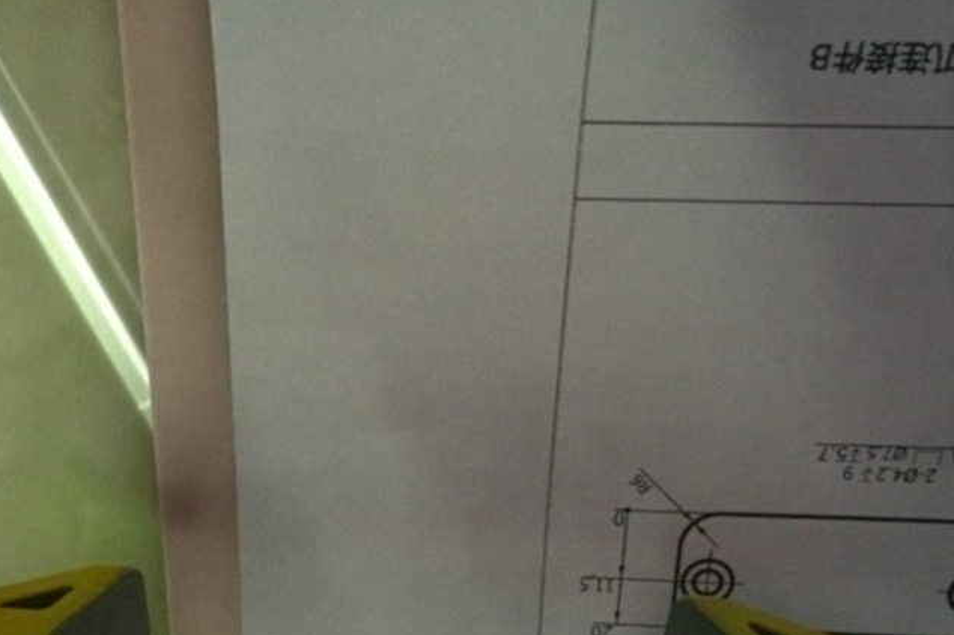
If the end effector should aim straight at the spot at pixel (948,330), what in-plane move is needed?
(A) 6.6 centimeters to the left / 3.3 centimeters up
(B) 6.6 centimeters to the right / 3.3 centimeters up
(C) 6.6 centimeters to the right / 3.3 centimeters down
(D) 6.6 centimeters to the left / 3.3 centimeters down
Answer:
B
Relative to the claw's center line in the wrist camera, how far up or down is the spot at pixel (775,277)?
(A) 3.9 centimeters up
(B) 3.9 centimeters down
Answer:
A
L/R offset to the spot at pixel (775,277) from the tips?
(A) 4.4 centimeters to the left
(B) 4.4 centimeters to the right
Answer:
B
